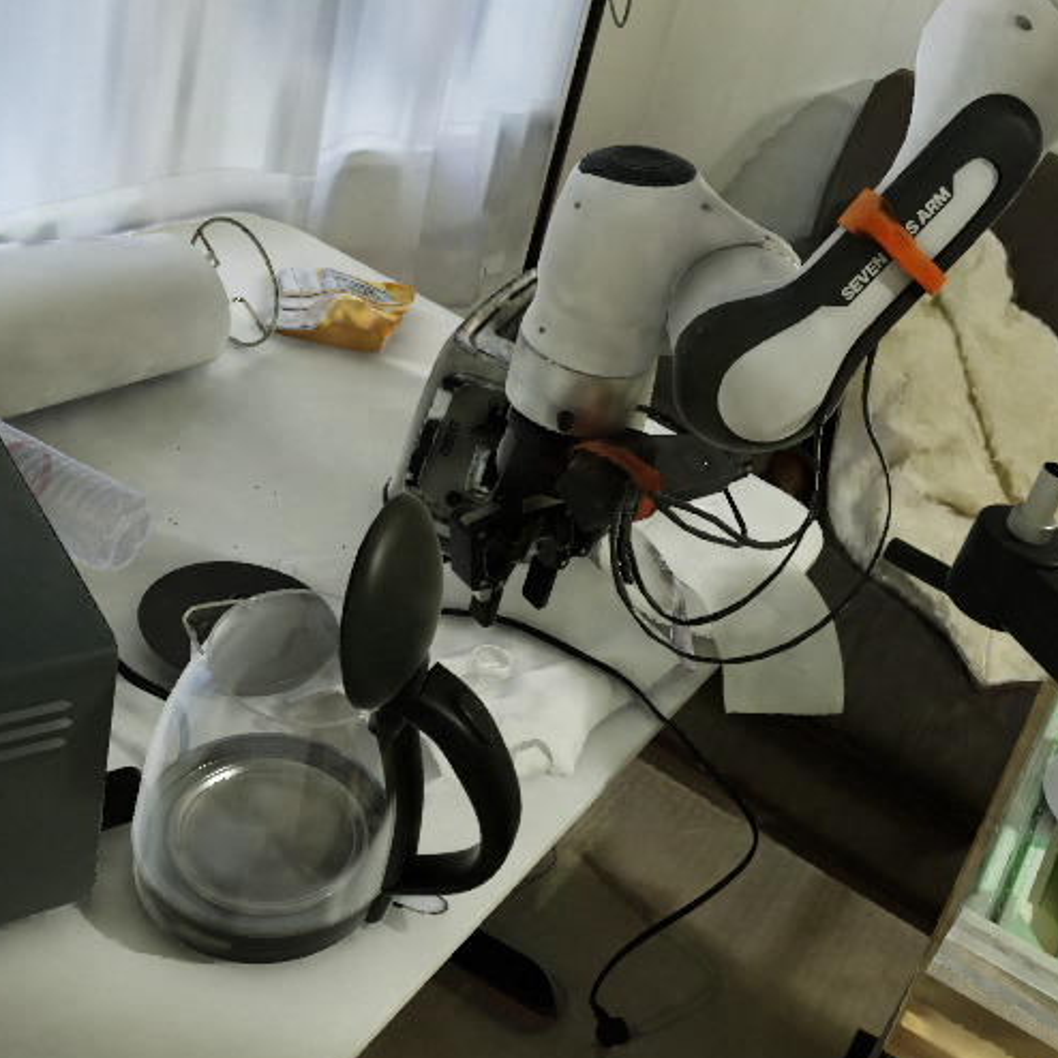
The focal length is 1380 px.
Set the gripper width for the glass electric kettle at column 281, row 802: how wide is it, in mm?
Answer: about 197 mm
Give the depth of the black power cord at column 607, row 1026 relative to the camera. Answer in mm.
Answer: about 1246 mm
What's the depth to the glass electric kettle at column 281, row 802, in mm?
Answer: about 724 mm
